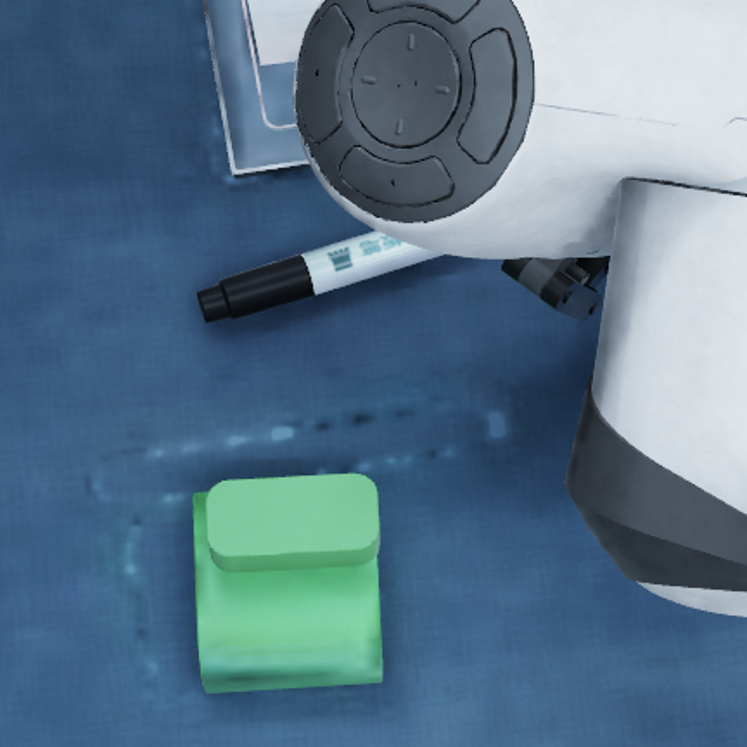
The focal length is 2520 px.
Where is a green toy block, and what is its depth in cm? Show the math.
Position in the image: (306, 554)
Opposite edges: (195, 587), (378, 577)
Size in pixels = sqrt((378 - 195)**2 + (587 - 577)**2) = 183 px
Actual size ~ 6.4 cm
Depth = focal length * actual size / size in pixels = 2520 * 6.4 / 183 = 88.1 cm
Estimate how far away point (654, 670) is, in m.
0.914
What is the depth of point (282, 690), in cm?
90.3
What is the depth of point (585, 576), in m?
0.926
